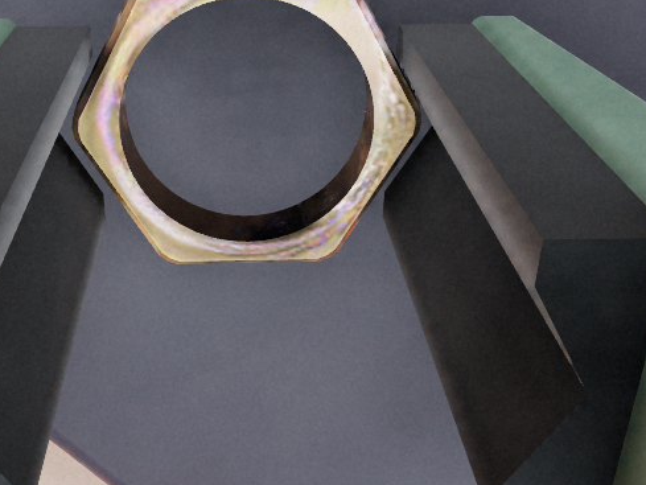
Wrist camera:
Measured point to point, the brass hex nut seen at (x=267, y=238) and pixel (x=45, y=282) are 2.9 cm apart.
Measured point to point, pixel (x=194, y=294) and pixel (x=489, y=200) are 8.7 cm apart.
Measured point to point, pixel (x=472, y=483) and pixel (x=403, y=373) are 2.8 cm apart.
Measured point to point, pixel (x=243, y=192) and pixel (x=608, y=57) are 5.3 cm apart.
Looking through the camera, pixel (x=608, y=57) is about 13.4 cm away.
